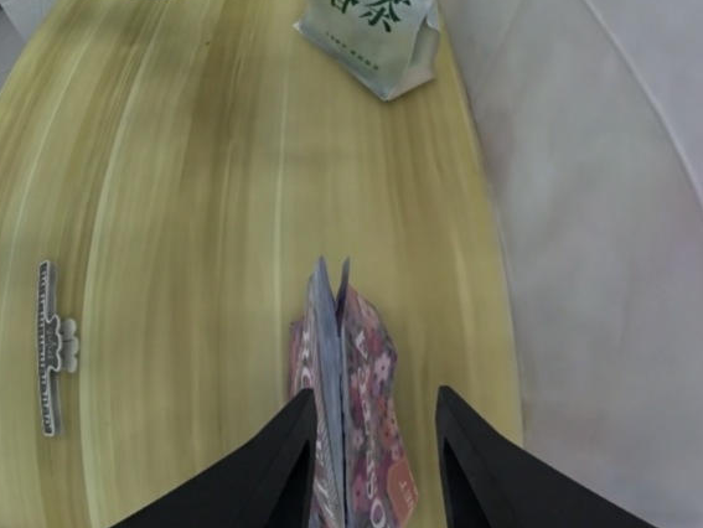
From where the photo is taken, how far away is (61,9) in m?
0.38

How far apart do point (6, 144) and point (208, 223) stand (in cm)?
31.0

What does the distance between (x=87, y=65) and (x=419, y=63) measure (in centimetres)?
39.0

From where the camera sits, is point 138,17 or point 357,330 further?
point 138,17

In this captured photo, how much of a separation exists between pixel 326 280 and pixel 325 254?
151mm

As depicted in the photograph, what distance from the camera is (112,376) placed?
0.818 ft

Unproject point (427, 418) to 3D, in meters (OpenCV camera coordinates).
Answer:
(0.055, 0.114, 0.260)

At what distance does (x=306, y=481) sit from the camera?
0.09m

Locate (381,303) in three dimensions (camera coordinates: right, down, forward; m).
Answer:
(0.022, 0.029, 0.284)

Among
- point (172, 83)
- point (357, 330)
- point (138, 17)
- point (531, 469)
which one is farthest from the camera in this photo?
point (138, 17)

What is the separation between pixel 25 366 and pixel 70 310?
7.3cm

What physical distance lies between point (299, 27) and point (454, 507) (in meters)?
0.44

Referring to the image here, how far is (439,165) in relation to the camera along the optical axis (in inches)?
12.81

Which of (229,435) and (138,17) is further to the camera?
(138,17)

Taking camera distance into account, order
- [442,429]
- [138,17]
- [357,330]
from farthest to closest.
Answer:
[138,17]
[357,330]
[442,429]

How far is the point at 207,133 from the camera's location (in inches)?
12.53

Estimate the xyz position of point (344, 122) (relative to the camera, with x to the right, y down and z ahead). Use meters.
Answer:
(-0.008, -0.129, 0.332)

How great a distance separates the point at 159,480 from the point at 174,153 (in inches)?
10.78

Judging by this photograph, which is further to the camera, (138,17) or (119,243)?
(138,17)

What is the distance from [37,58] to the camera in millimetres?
344

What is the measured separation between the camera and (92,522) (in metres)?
0.21

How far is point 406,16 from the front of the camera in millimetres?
259

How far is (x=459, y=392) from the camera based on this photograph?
26.8 cm
